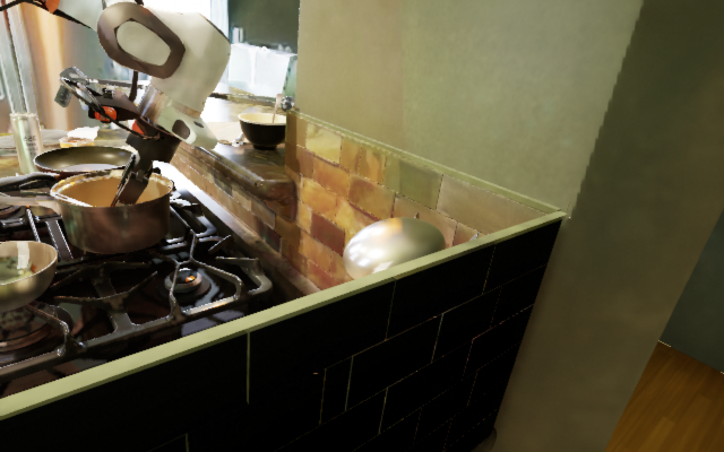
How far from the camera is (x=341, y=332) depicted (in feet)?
0.859

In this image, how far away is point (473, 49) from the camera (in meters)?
0.473

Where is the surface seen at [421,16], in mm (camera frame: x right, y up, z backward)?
(71, 253, -519)

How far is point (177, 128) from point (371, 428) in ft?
1.770

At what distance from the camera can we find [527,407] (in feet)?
1.655

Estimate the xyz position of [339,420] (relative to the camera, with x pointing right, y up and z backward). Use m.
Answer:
(-0.015, -0.136, -0.299)

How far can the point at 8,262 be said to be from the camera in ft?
1.963

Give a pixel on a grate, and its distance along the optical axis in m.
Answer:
(10, 373), 0.499 m

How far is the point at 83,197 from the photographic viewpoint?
0.768m

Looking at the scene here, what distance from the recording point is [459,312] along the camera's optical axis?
1.161 ft

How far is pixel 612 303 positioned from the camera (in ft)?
1.344

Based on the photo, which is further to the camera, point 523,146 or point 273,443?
point 523,146

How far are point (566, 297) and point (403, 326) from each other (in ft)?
0.749

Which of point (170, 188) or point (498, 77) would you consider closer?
point (498, 77)

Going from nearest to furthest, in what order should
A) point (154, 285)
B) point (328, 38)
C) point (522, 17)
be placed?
point (522, 17)
point (328, 38)
point (154, 285)

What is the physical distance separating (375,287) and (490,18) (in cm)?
34.0

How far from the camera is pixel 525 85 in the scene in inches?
17.16

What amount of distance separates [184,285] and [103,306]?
12.8 centimetres
